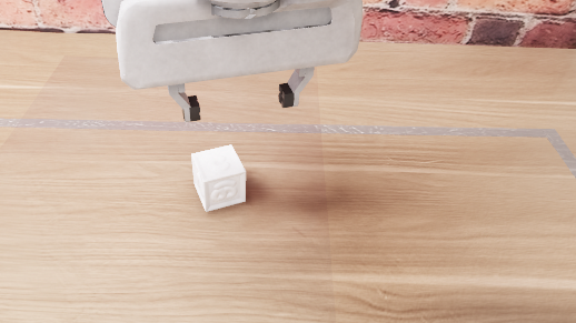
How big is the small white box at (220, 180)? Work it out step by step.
True size ≈ 7.1 cm
Edge pixels: (212, 148), (227, 206)
Size in the image = √((227 - 212)² + (206 - 148)²) = 60 px
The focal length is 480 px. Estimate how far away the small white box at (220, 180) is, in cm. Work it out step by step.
Distance = focal length × true size / size in the image = 480 × 7.1 / 60 = 56.8 cm
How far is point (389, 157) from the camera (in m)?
0.644
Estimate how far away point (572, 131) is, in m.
0.690
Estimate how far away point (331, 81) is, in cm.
78.0
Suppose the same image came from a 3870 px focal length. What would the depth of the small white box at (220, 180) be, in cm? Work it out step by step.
Distance = focal length × true size / size in the image = 3870 × 7.1 / 60 = 457.9 cm
